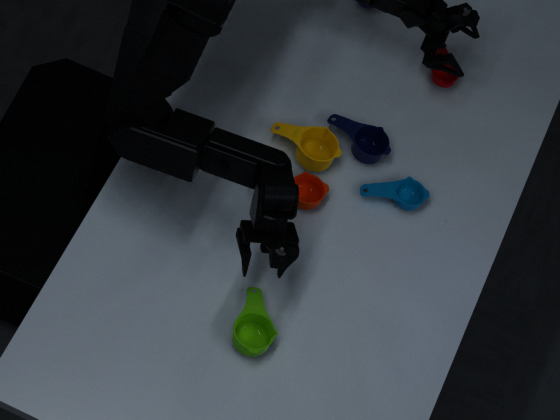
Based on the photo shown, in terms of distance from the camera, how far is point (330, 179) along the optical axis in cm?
337.4

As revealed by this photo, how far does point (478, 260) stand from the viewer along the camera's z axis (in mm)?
3350

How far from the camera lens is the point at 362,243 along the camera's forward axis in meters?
3.31

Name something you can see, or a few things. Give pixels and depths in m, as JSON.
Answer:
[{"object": "yellow measuring cup", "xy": [319, 155], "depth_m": 3.396}, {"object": "green measuring cup", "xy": [255, 322], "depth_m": 3.149}, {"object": "dark blue measuring cup", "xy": [372, 150], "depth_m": 3.432}, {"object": "light blue measuring cup", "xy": [410, 197], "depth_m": 3.392}]

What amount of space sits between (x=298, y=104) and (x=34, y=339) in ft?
2.57

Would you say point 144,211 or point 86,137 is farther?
point 86,137

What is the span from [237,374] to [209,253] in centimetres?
26.0

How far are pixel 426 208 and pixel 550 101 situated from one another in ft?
1.41

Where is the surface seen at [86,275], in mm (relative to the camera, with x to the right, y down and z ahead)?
(-365, 124, 3137)

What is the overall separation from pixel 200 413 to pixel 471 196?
0.78 m

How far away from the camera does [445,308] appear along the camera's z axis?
3.27 metres

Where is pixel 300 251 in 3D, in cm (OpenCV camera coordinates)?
(4.0, 8.2, 326.8)

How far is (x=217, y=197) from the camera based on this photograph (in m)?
3.29

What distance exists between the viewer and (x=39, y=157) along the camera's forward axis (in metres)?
3.83

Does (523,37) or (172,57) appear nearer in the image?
(172,57)

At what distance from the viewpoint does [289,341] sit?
315.8cm

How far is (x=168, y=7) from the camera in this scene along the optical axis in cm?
287.7
